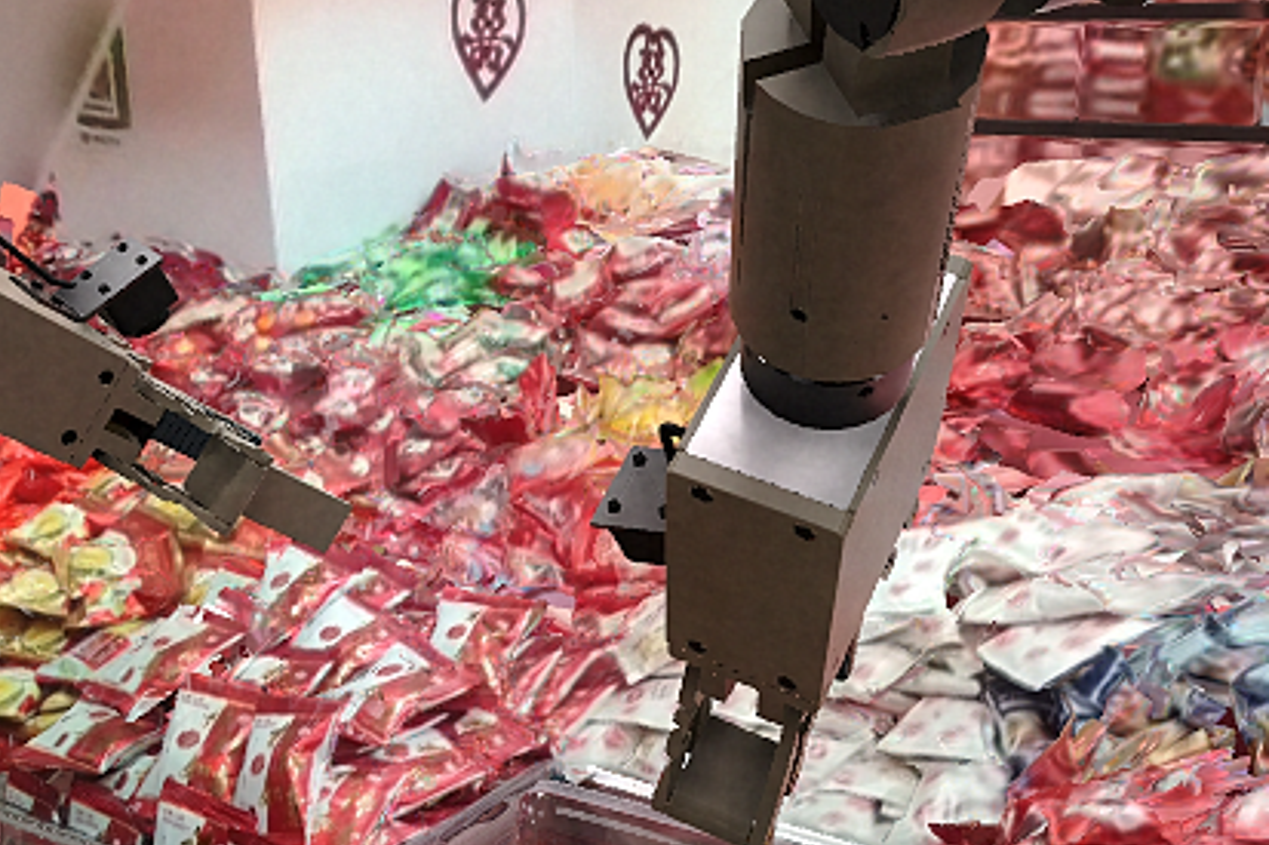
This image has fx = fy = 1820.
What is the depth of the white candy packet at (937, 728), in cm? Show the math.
True size ≈ 4.1 cm
Opposite edges: (894, 728), (979, 728)
Size in the image = 979 − 894 = 85 px
Distance from the camera = focal length × true size / size in the image = 1820 × 4.1 / 85 = 87.8 cm
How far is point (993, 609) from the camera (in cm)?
86.0
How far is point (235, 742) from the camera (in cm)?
79.4
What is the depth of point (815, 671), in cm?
41.8
